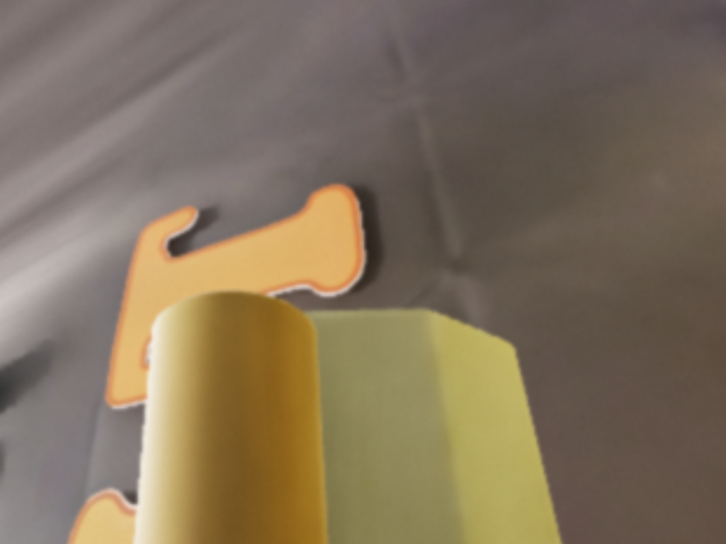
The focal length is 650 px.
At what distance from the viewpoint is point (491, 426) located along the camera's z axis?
0.123 meters

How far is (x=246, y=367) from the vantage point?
74 millimetres

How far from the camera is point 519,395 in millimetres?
135

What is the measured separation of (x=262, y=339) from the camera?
76 mm

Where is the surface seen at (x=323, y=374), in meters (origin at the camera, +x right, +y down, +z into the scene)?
(-0.008, 0.019, 0.118)

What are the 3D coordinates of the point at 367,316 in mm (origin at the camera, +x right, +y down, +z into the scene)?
(0, 9, 127)

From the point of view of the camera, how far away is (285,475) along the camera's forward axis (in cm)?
6.9

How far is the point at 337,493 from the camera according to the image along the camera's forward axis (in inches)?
4.14

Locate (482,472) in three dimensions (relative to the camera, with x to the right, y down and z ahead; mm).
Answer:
(20, 35, 114)

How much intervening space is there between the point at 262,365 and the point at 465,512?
0.051 metres

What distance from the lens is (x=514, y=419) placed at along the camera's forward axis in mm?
129

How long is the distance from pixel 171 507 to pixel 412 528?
50 millimetres

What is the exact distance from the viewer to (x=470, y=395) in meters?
0.123

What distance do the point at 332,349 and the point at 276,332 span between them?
44 millimetres

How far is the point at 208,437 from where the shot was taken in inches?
2.68
